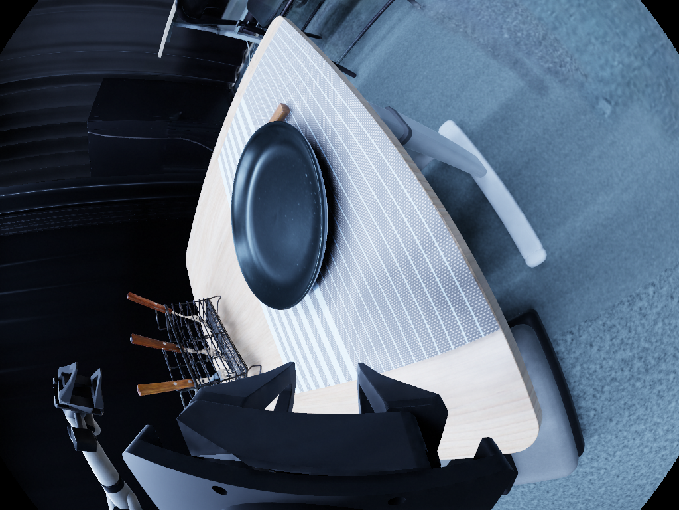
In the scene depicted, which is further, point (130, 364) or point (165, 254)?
point (165, 254)

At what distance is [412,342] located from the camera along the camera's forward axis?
0.650 feet

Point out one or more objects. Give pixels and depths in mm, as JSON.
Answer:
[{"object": "black wire utensil basket", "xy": [210, 307], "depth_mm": 510}, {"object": "black plate", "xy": [272, 249], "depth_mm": 326}]

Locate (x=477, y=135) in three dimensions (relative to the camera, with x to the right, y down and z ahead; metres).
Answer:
(0.394, -0.343, 0.657)

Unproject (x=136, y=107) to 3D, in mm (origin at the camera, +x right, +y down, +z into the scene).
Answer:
(-1223, -887, 1148)

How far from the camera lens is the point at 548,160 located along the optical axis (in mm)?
520

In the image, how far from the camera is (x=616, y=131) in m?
0.361

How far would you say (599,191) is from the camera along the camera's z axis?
1.409 feet

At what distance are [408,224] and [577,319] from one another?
2.193 feet

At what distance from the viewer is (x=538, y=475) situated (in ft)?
1.294

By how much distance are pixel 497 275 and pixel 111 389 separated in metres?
1.790

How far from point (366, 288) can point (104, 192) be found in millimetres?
1675

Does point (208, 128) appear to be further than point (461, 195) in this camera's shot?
Yes

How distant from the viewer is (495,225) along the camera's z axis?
660mm

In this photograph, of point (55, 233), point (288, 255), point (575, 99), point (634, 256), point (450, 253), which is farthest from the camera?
point (55, 233)

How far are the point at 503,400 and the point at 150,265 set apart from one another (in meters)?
1.819

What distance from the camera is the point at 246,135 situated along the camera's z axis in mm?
379

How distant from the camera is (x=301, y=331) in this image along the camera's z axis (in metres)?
0.316
